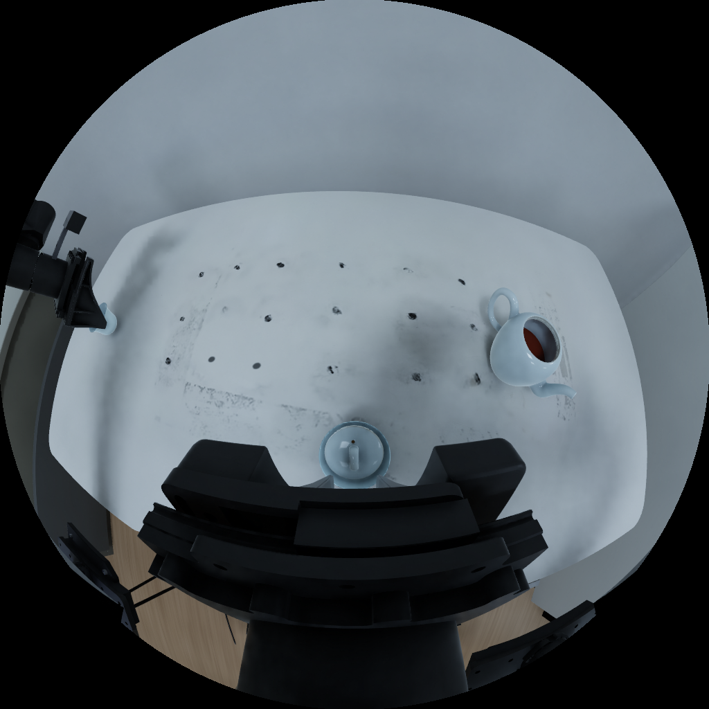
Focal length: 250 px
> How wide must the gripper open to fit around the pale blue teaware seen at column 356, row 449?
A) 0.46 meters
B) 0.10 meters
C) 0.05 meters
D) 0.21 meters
C
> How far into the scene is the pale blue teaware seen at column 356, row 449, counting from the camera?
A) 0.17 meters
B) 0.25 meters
A
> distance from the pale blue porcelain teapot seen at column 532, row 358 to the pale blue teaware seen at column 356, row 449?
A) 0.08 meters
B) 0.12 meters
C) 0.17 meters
C
